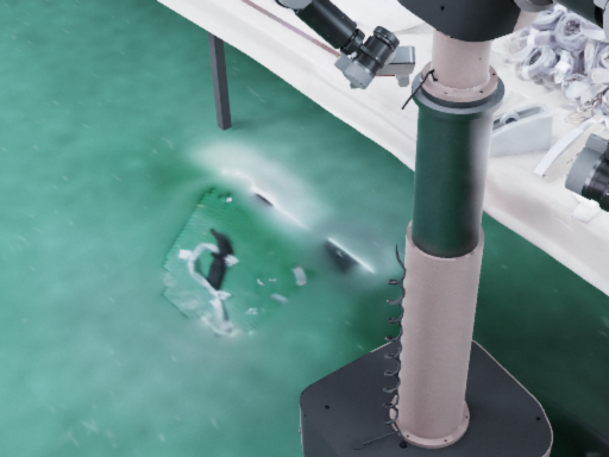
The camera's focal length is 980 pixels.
3D distance between the grey tape dispenser @ (523,136) and the strap coil @ (571,45) ... 0.34 m
camera-to-grey tape dispenser @ (523,136) distance ... 2.25 m
pixel (334,452) depth (from camera) ... 2.31 m
farther object (the strap coil @ (571,45) | pixel (420,74)) ... The strap coil @ (571,45)
closest between pixel (353,69) and pixel (368,19) ... Pixel (353,69)
measured depth of pixel (431,117) ... 1.73 m
3D distance between pixel (368,19) and pixel (431,117) ... 1.07 m
more remote of pixel (453,41) and pixel (554,155) ... Pixel (554,155)
